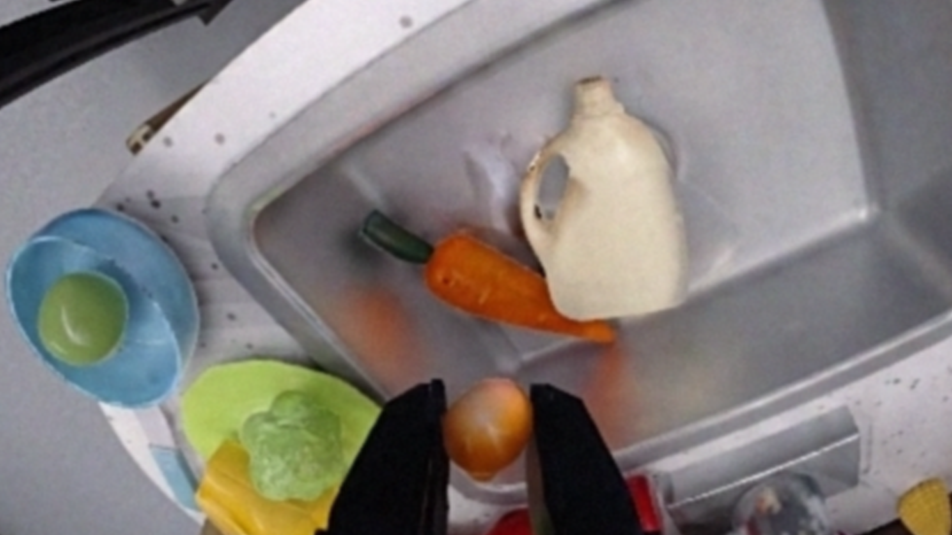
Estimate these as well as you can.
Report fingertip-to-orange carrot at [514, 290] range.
106mm
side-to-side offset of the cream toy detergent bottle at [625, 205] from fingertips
Right 49mm
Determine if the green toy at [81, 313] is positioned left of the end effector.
Yes
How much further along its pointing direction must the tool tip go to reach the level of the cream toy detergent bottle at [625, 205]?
91mm
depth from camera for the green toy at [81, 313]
142mm
